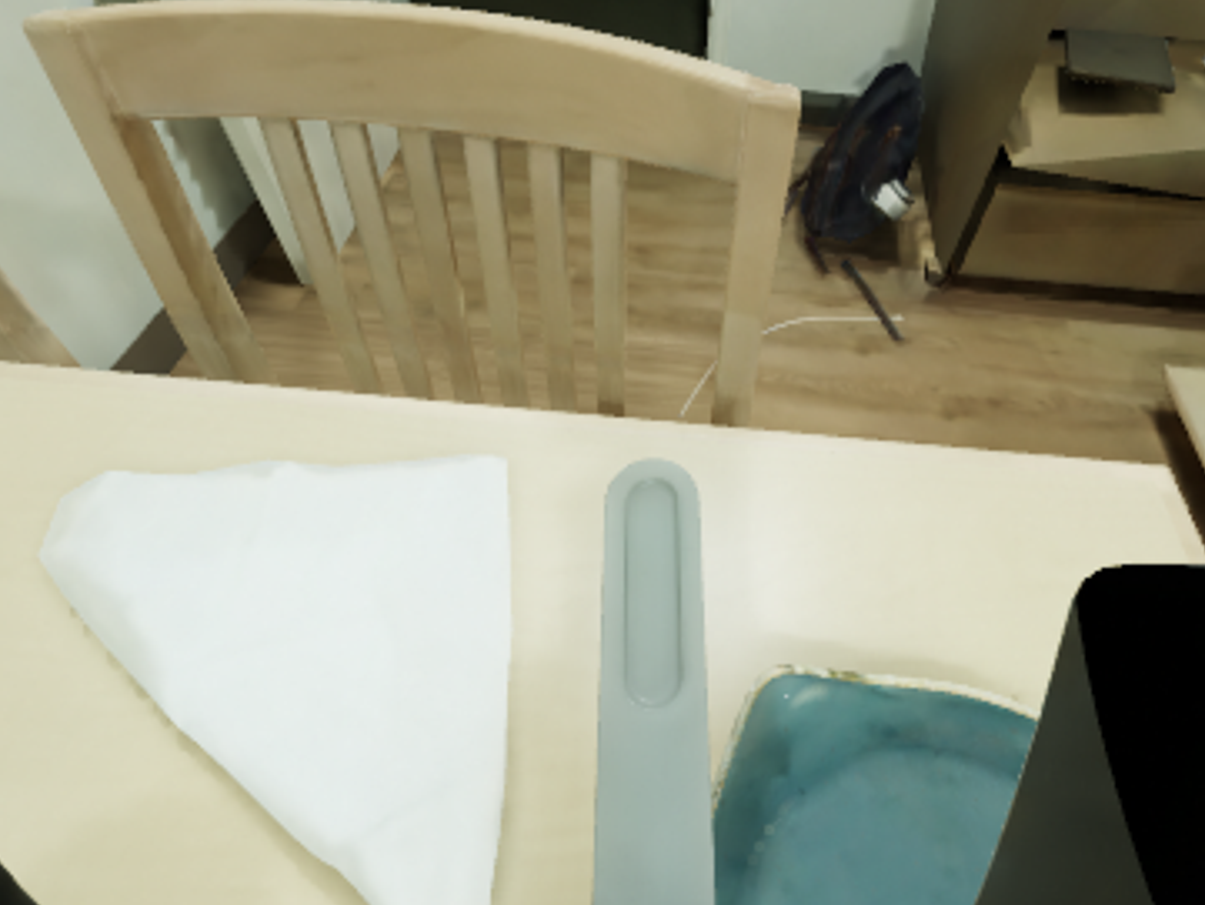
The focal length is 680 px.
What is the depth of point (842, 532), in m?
0.332
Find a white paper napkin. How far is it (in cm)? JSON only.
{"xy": [382, 743], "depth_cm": 25.1}
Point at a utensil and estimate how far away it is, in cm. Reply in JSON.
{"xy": [659, 729], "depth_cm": 11.4}
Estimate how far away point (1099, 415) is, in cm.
145.4
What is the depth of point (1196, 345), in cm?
160.9
